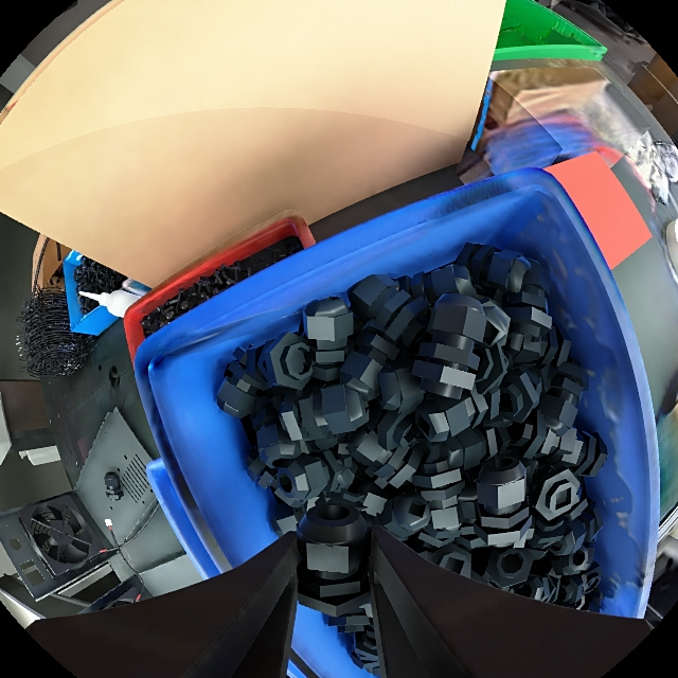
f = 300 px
**depth check: the spot at (32, 217) vs the black cable gland at (333, 541), which is farther
Answer in a sentence.**
Between the spot at (32, 217) and the black cable gland at (333, 541), the object deeper in the scene is the spot at (32, 217).

**How much distance separates the camera from the spot at (107, 259)? Answer in a sentence.**
The scene depth at the spot at (107, 259) is 154 mm.

**For the black wire cylinder at (57, 356) and the spot at (236, 391), whose distance to the camera is larger? Answer in a sentence.**
Between the black wire cylinder at (57, 356) and the spot at (236, 391), the object deeper in the scene is the black wire cylinder at (57, 356).

**what is distance of the spot at (298, 109) to the camera
Answer in a sentence.**
In this image, the depth of the spot at (298, 109) is roughly 124 mm.

